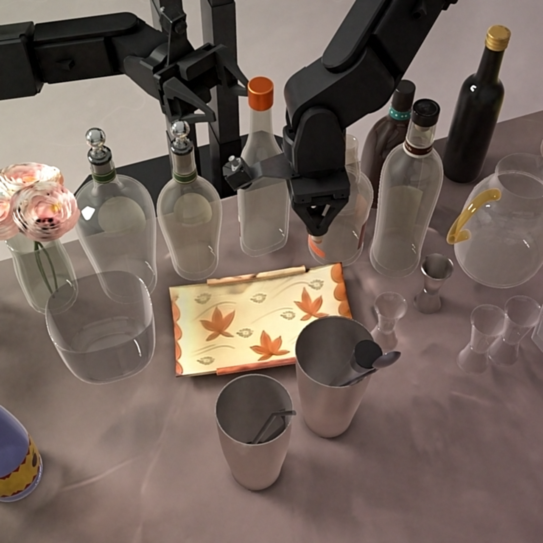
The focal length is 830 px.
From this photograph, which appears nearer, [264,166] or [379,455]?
[264,166]

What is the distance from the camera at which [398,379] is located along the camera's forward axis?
110.2cm

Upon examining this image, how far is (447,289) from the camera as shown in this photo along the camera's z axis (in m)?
1.185

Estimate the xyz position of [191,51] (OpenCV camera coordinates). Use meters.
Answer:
(-0.109, -0.299, 1.119)

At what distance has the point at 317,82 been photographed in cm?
86.4

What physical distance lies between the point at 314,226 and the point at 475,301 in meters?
0.310

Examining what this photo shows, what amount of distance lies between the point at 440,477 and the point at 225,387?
310 millimetres

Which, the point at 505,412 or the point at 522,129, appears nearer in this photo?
the point at 505,412

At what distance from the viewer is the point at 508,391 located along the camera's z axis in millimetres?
1092

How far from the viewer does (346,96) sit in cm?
86.1

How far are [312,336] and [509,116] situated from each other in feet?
6.217

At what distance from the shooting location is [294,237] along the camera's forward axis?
1238mm

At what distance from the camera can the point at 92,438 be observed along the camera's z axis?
1.050 m

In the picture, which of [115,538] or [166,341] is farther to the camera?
[166,341]

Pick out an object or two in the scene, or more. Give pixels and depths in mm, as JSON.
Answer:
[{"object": "cream rectangular slab", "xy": [260, 312], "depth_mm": 1148}, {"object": "large clear glass container", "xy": [102, 344], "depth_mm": 1125}, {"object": "tall clear bottle", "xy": [413, 213], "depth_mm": 1067}]

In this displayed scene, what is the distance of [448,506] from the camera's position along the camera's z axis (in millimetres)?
1002

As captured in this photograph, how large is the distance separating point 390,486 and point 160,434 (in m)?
0.296

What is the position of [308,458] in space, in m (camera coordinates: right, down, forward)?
(0.047, 0.235, 1.036)
